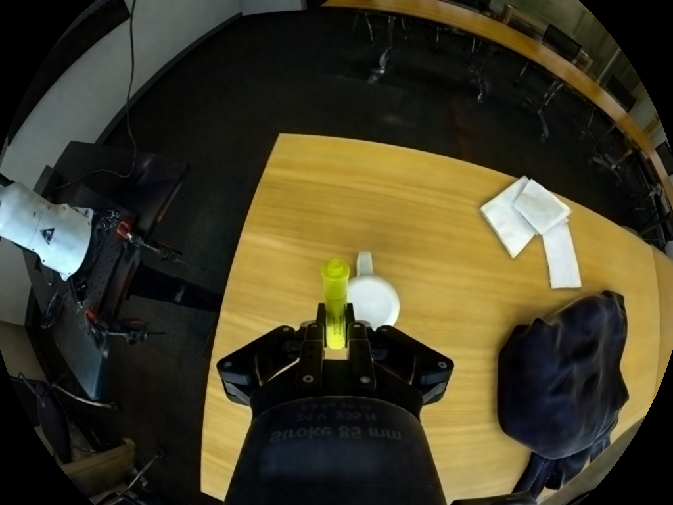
* **depth order the white paper napkin at pixel (562,258) vs the chair at pixel (114,406) - farther:** The chair.
* **point (384,427) distance to camera:** 2.3 inches.
* **foreground pick, point (443,267) vs point (375,169):** Point (443,267).
* **the chair at pixel (114,406) → the white paper napkin at pixel (562,258) length:** 85.7 inches.
* **estimated 3D distance, the dark blue jacket at pixel (555,387) to point (448,194):** 15.9 inches.
* **point (450,312) depth estimate:** 13.7 inches.
* **point (390,157) ↔ point (443,267) distance:** 9.3 inches.
